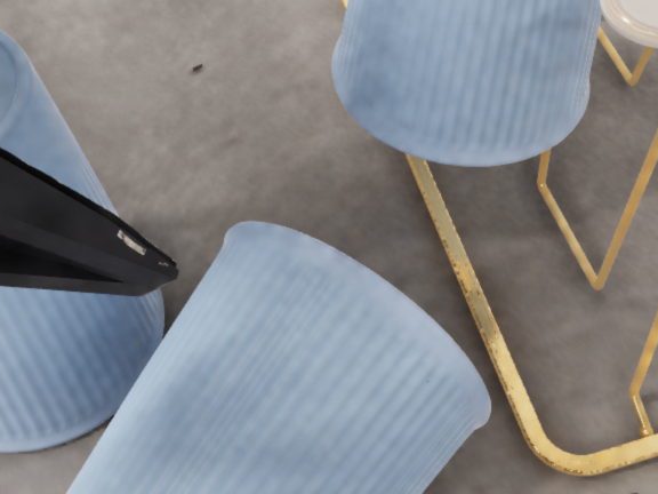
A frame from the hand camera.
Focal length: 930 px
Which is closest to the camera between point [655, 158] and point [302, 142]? point [655, 158]
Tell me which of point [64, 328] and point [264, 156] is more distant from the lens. point [264, 156]
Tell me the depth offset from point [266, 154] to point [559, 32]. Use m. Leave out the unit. -0.086
